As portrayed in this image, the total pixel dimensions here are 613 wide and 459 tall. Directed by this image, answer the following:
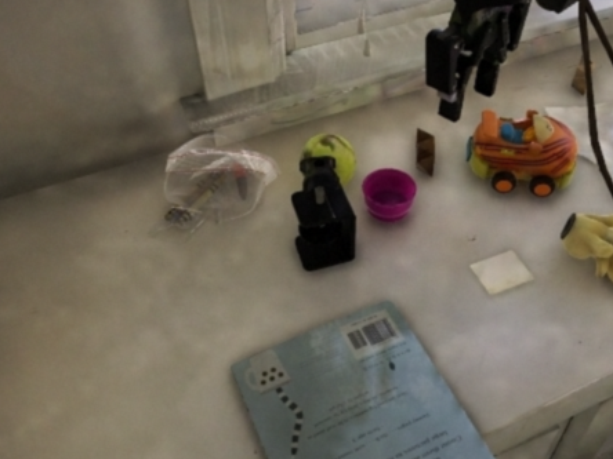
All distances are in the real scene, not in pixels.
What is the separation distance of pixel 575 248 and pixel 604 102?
0.303m

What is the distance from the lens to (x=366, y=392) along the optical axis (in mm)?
555

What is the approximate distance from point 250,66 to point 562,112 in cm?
39.6

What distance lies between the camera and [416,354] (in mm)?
577

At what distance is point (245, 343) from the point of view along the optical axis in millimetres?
611

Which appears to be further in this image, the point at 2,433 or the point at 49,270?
the point at 49,270

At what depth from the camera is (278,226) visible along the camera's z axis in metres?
0.705

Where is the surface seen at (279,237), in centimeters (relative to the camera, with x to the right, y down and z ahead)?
(-2.7, 0.8, 69.5)

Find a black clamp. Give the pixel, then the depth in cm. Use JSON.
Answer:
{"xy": [333, 237], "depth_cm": 64.3}

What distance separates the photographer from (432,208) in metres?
0.712

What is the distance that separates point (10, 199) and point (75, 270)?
0.144m

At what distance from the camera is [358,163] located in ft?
2.513

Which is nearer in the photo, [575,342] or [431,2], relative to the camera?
[575,342]

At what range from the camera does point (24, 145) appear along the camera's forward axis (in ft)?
2.345

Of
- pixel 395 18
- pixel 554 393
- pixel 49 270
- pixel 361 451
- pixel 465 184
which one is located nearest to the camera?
pixel 361 451

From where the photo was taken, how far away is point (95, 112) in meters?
0.719

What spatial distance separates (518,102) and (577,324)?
0.342 metres

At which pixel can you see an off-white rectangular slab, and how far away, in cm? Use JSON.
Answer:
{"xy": [496, 269], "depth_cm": 65.0}

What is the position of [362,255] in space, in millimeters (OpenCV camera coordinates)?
(59, 26, 673)
